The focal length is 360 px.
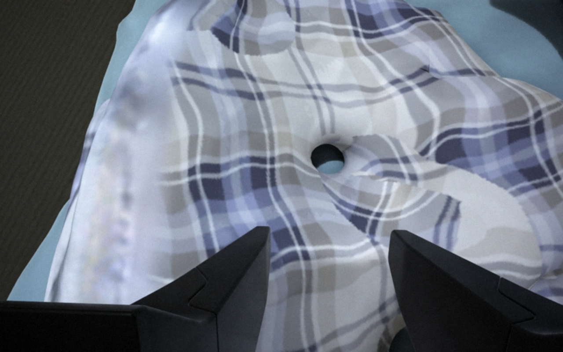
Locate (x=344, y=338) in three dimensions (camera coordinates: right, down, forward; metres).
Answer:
(0.025, 0.064, 0.145)

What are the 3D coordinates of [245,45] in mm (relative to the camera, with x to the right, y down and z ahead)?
(-15, -55, 154)

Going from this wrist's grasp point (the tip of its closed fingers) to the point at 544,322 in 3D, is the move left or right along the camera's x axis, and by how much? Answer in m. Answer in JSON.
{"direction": "right", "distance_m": 0.025}

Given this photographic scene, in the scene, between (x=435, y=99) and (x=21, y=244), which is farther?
(x=21, y=244)

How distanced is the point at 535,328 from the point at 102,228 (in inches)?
4.70

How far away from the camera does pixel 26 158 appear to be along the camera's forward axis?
131.8 cm

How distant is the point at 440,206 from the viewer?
0.15 metres

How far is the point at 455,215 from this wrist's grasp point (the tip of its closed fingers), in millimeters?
68

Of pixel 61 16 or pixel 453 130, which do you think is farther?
pixel 61 16

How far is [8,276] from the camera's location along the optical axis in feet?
3.92

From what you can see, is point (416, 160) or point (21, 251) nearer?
point (416, 160)

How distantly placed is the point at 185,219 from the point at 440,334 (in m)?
0.09

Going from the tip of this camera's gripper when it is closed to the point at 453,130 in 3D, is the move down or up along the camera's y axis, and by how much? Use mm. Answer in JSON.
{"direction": "up", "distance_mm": 40}

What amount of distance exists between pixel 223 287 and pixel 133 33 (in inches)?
9.92

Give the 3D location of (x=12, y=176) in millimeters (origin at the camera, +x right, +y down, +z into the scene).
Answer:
(-966, 1, 1308)

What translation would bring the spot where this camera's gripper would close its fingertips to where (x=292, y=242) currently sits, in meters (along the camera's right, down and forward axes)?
(-0.010, 0.006, 0.040)

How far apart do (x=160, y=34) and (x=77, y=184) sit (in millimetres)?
81

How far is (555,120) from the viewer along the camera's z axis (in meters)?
0.15

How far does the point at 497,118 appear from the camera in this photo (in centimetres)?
15.2

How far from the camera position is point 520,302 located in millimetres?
61

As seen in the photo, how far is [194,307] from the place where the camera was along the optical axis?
58 mm

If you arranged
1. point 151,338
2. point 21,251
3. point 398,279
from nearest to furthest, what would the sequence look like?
point 151,338, point 398,279, point 21,251

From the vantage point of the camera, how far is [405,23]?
18.7 cm

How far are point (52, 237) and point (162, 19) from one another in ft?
0.64

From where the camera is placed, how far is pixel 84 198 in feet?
0.40

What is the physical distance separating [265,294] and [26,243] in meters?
1.42

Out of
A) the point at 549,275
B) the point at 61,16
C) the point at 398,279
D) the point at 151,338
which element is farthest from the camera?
the point at 61,16
